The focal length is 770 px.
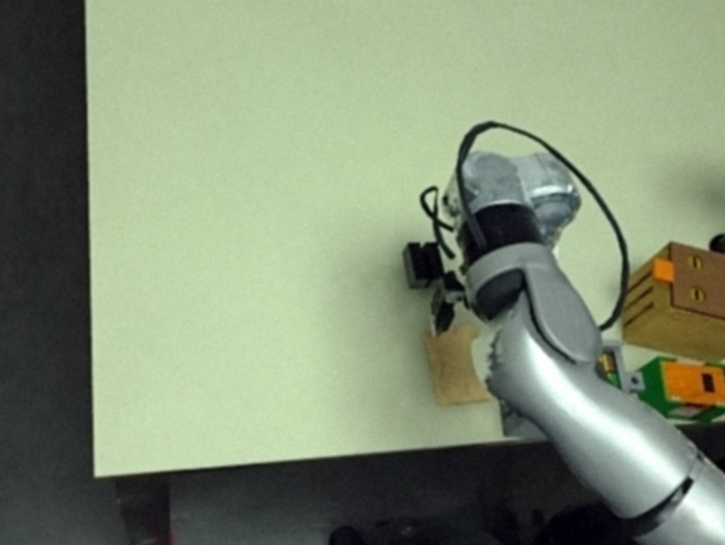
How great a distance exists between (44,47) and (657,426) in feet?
5.619

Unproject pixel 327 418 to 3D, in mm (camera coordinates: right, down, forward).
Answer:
(-33, 138, 720)

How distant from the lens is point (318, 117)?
2.908 ft

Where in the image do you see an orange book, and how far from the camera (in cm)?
(700,390), 78.1 cm

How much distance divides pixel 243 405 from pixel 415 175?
13.18 inches

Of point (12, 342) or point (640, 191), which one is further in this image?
point (12, 342)

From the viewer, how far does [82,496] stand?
4.441 feet

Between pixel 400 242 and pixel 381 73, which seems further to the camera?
pixel 381 73

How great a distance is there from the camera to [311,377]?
2.413ft

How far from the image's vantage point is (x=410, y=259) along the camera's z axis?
2.624 ft

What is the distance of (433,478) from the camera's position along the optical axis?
152.5 centimetres

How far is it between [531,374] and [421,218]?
408 millimetres

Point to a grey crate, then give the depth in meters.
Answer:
(634, 385), 0.732 meters

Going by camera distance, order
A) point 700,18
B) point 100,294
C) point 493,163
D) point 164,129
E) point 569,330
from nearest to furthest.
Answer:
1. point 569,330
2. point 493,163
3. point 100,294
4. point 164,129
5. point 700,18

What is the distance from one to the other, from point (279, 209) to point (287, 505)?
0.797 m

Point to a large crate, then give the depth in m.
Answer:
(718,320), 0.772 m

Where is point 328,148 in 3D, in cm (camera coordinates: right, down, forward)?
(-3.7, -13.6, 86.9)

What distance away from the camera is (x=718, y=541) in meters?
0.441

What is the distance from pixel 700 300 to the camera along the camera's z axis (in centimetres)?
77.0

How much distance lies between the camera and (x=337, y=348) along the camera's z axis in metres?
0.757
